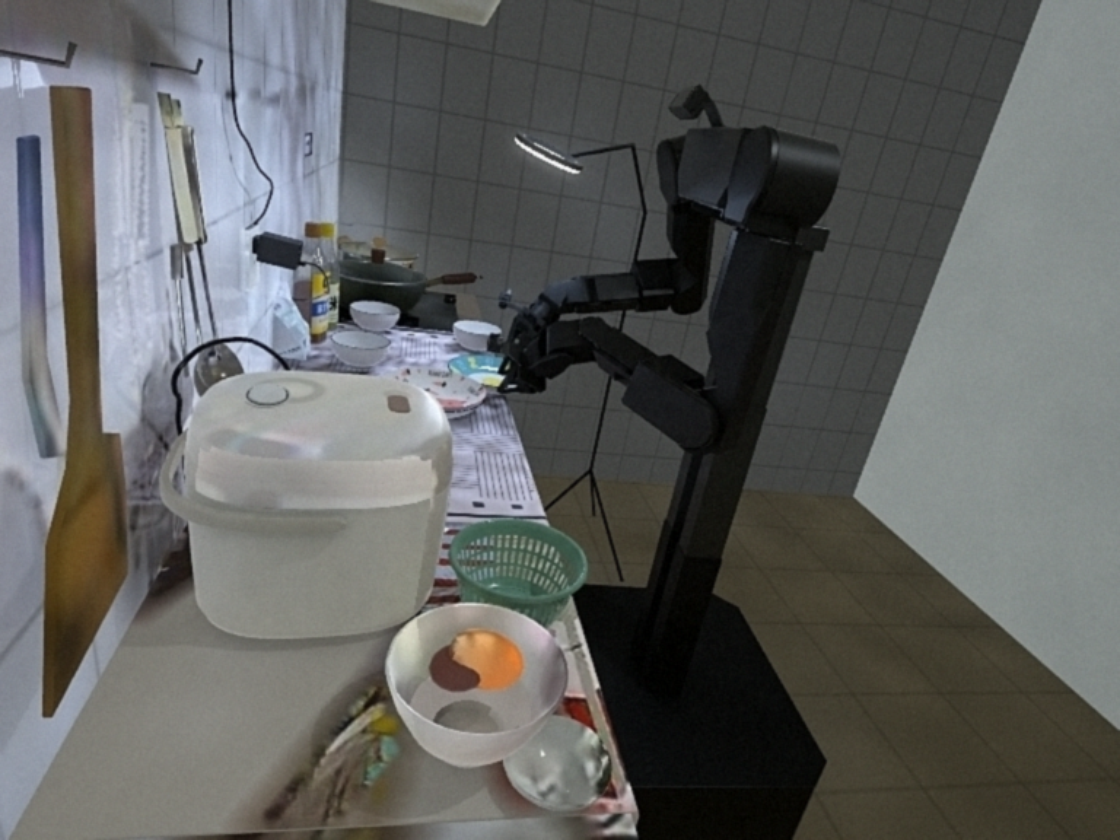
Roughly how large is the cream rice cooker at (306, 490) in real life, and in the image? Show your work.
True size ≈ 26.9 cm
Edge pixels: (306, 372), (306, 637)
Size in pixels = 637 − 372 = 265 px
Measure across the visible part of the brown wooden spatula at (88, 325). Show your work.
True size ≈ 35.1 cm
Edge pixels: (84, 654), (91, 98)
Size in pixels = √((91 − 84)² + (654 − 98)²) = 556 px
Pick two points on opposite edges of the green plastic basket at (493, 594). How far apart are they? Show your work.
True size ≈ 14.5 cm
Edge pixels: (449, 546), (579, 587)
Size in pixels = √((579 − 449)² + (587 − 546)²) = 136 px
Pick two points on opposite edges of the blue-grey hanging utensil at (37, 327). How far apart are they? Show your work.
True size ≈ 19.0 cm
Edge pixels: (20, 137), (49, 457)
Size in pixels = √((49 − 20)² + (457 − 137)²) = 321 px
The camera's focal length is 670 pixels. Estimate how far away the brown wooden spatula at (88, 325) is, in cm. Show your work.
Depth = focal length × true size ÷ size in pixels = 670 × 35.1 ÷ 556 = 42.3 cm
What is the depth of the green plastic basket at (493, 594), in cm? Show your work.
Depth = focal length × true size ÷ size in pixels = 670 × 14.5 ÷ 136 = 71.4 cm
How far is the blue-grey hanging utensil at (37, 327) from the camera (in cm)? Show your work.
Depth = focal length × true size ÷ size in pixels = 670 × 19.0 ÷ 321 = 39.7 cm
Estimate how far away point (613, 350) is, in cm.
112.2
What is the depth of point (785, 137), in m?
0.878
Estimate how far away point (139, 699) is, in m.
0.572
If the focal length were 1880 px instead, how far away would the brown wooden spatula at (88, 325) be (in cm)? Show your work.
Depth = focal length × true size ÷ size in pixels = 1880 × 35.1 ÷ 556 = 118.7 cm
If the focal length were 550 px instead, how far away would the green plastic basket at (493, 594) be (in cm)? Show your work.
Depth = focal length × true size ÷ size in pixels = 550 × 14.5 ÷ 136 = 58.6 cm
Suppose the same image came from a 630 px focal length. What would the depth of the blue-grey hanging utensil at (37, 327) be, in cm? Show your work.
Depth = focal length × true size ÷ size in pixels = 630 × 19.0 ÷ 321 = 37.3 cm
